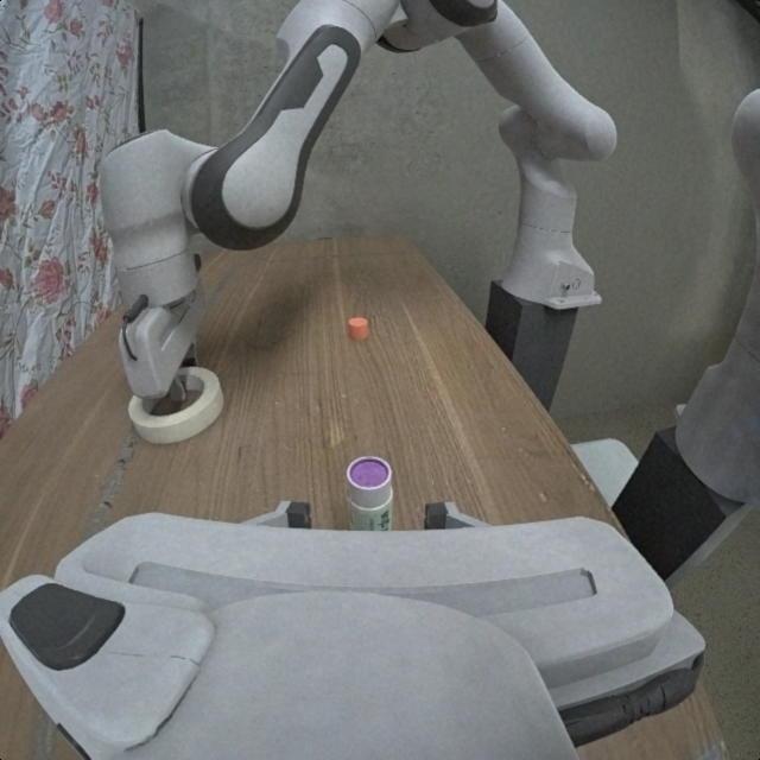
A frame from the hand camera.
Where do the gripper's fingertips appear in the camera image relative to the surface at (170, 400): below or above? Below.
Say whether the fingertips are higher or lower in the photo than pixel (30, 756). Higher.
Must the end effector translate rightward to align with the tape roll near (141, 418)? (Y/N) N.
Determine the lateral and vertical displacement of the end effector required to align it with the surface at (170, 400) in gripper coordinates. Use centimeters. 25.1 left; 2.7 up
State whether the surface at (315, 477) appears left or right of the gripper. left
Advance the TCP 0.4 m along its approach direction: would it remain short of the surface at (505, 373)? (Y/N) N.
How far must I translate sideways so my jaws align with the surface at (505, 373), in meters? 0.165 right
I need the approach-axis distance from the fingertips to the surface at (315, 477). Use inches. 5.1
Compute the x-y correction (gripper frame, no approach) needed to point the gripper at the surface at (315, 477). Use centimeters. 5.1 left; 2.6 down
